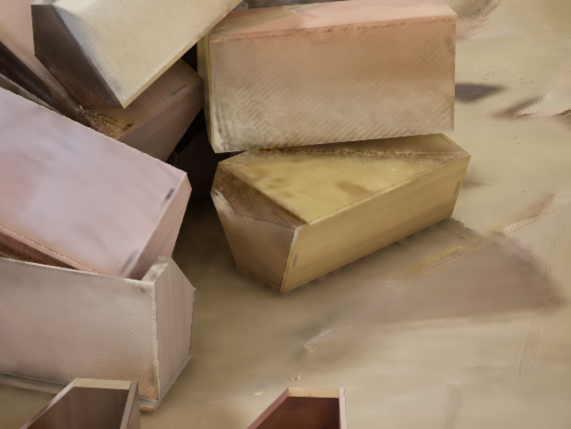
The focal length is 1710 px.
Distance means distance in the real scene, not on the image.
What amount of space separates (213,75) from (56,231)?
132 mm

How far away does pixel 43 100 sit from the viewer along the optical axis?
0.841 meters

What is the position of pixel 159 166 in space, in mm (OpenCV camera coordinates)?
(-55, -21, 738)

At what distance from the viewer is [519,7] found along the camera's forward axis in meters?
1.165

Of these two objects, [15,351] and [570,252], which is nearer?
[15,351]

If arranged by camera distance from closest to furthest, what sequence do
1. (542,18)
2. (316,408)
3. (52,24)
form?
(316,408)
(52,24)
(542,18)

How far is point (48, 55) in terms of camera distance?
80.4cm

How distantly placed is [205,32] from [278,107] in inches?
2.06

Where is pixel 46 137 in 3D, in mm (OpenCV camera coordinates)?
(-104, -33, 746)

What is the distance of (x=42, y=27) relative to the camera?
78.7 centimetres

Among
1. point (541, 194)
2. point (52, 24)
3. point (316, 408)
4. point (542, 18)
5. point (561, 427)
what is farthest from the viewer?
point (542, 18)

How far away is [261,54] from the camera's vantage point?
0.820 m

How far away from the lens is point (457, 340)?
0.786 m

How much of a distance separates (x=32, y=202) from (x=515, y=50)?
17.91 inches

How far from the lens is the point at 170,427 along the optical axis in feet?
2.383

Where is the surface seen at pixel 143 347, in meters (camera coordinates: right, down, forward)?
(-0.061, 0.057, 0.728)

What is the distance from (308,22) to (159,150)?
3.87 inches

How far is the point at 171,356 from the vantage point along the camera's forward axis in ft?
2.448

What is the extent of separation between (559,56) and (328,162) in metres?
0.297

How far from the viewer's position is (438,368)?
76.6cm

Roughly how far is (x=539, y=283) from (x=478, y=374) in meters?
0.089

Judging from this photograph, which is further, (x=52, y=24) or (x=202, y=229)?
(x=202, y=229)

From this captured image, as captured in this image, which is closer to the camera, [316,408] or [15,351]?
[316,408]
